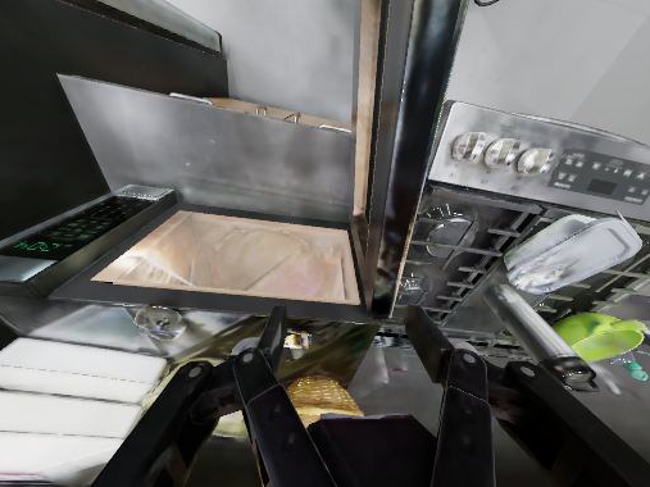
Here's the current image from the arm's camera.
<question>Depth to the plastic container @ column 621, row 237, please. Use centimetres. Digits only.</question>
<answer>38.0</answer>
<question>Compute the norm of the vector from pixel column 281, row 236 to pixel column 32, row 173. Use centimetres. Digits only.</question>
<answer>44.3</answer>
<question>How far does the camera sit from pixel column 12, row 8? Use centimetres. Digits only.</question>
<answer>30.6</answer>
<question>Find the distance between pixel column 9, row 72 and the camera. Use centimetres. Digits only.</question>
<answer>31.3</answer>
